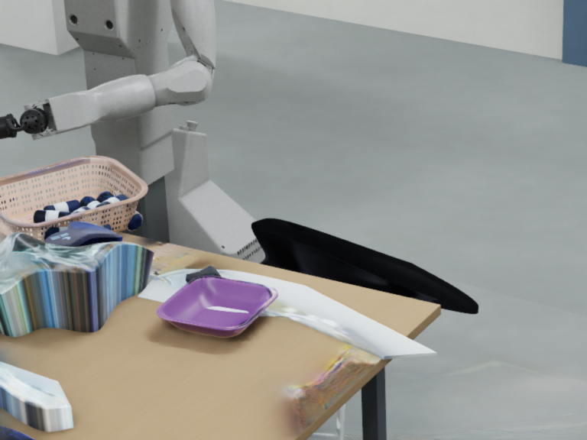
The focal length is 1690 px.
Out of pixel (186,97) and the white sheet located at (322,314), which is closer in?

The white sheet located at (322,314), by the look of it.

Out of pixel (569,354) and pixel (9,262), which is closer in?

Pixel (9,262), by the look of it.

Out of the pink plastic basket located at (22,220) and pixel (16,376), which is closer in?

Pixel (16,376), by the look of it.

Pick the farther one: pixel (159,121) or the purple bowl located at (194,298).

It's pixel (159,121).

